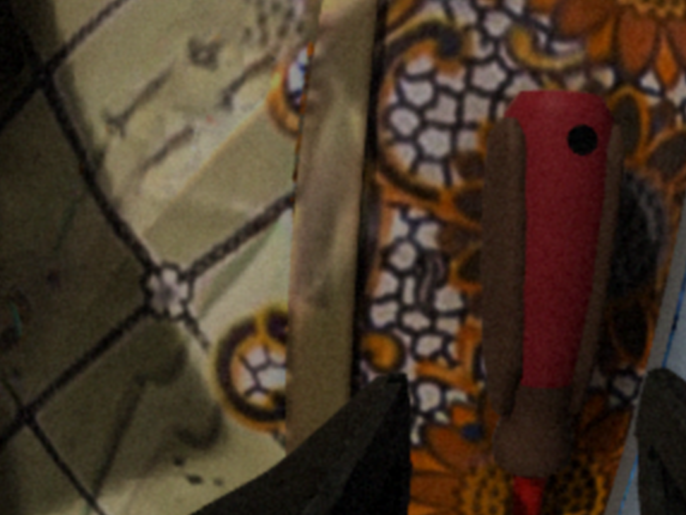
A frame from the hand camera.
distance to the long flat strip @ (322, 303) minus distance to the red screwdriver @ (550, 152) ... 4 cm.
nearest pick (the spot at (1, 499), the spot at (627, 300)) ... The spot at (627, 300).
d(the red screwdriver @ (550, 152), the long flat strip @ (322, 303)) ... 6 cm.
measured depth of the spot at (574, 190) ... 11 cm.
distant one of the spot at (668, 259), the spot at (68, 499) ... The spot at (68, 499).
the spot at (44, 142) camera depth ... 15 cm.
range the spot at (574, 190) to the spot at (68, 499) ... 17 cm.
